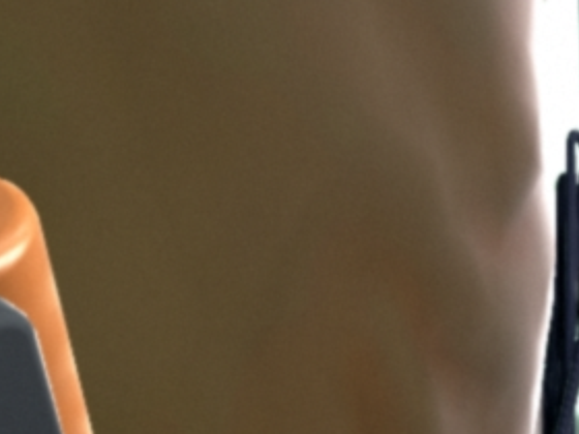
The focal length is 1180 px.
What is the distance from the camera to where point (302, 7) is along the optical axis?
407 millimetres

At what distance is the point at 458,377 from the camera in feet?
1.519

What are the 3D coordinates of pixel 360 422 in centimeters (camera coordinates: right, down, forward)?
(2.5, 7.2, 40.9)

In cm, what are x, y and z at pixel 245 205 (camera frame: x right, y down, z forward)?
(-1.4, -0.3, 37.3)

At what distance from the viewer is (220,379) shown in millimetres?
358

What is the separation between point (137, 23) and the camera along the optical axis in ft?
1.166

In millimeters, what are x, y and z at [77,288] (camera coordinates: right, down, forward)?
(-57, 19, 324)

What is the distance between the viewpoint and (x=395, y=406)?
419 millimetres

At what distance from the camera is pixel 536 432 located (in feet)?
2.216

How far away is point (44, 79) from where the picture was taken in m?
0.325

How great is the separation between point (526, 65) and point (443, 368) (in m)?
0.162

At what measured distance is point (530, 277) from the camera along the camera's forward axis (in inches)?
21.12

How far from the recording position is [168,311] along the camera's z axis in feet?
1.130
